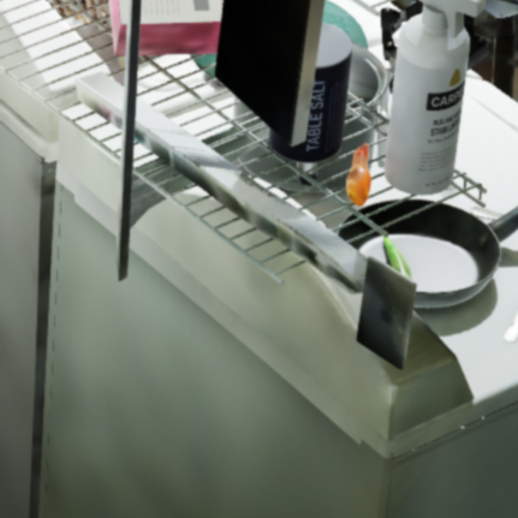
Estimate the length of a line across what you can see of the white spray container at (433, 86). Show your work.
Actual size ~ 7.8 cm
Edges: (394, 79), (463, 92)
Size in pixels = sqrt((463 - 394)**2 + (92 - 79)**2) = 70 px
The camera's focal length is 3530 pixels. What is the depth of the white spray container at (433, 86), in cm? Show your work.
Depth = focal length * actual size / size in pixels = 3530 * 7.8 / 70 = 393.3 cm
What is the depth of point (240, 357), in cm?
426.7
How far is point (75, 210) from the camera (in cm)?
447.1
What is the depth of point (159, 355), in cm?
441.7
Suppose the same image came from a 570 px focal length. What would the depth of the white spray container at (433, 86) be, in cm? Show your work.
Depth = focal length * actual size / size in pixels = 570 * 7.8 / 70 = 63.5 cm
